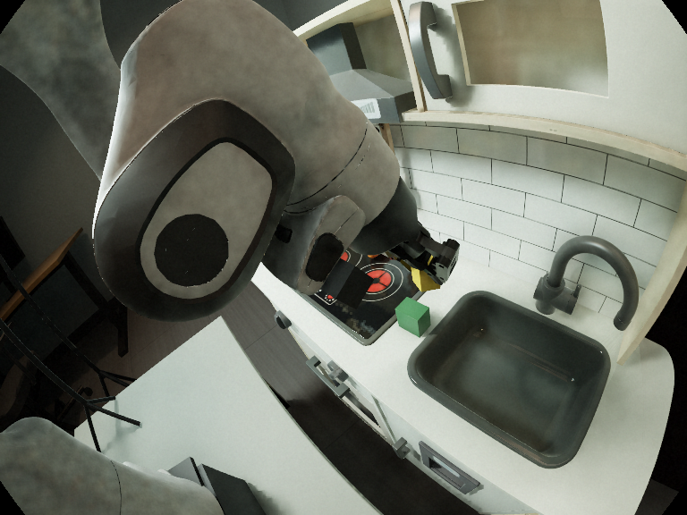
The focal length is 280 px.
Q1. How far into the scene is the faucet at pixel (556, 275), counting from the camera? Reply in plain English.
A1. Estimated at 27.8 centimeters.

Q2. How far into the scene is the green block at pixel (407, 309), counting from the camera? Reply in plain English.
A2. Estimated at 35.3 centimeters.

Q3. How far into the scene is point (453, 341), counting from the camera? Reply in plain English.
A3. Estimated at 37.4 centimeters.

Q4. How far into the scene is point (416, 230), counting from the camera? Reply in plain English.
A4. Estimated at 22.8 centimeters.

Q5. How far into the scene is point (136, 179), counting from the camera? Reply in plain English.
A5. Estimated at 8.7 centimeters.

